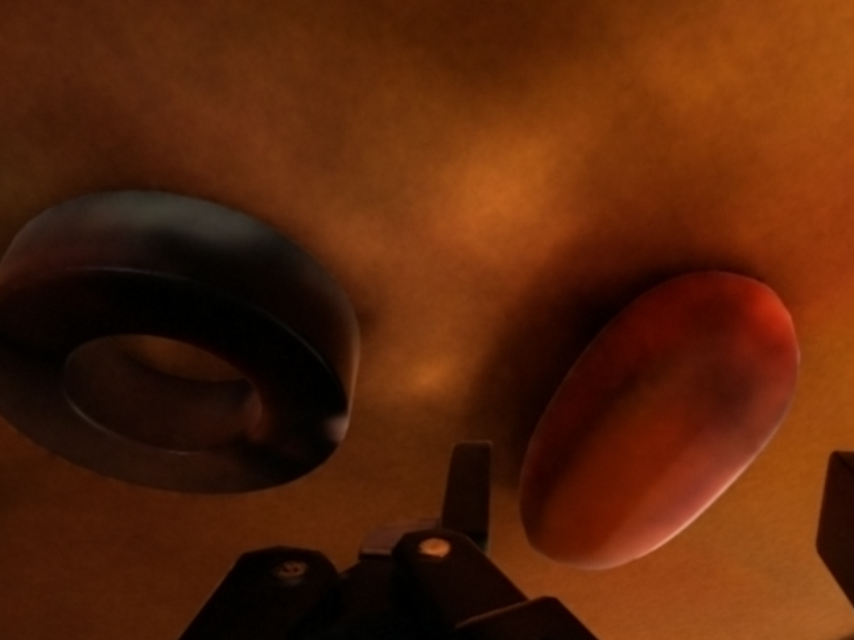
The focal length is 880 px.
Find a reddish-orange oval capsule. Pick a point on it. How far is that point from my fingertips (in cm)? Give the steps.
Where the fingertips would meet: at (650, 480), depth ≈ 17.3 cm
Reddish-orange oval capsule: at (630, 450), depth ≈ 16.4 cm
Ahead = object depth − fingertip depth = 16.4 − 17.3 = -0.9 cm
Right of the fingertips ≈ -0.5 cm
Down from the fingertips ≈ -0.7 cm
Total distance = √(ahead² + right² + down²) = √((-0.9)² + (-0.5)² + (-0.7)²) = 1.2 cm
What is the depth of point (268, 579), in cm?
11.1
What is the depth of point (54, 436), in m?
0.168
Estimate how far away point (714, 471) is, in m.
0.169
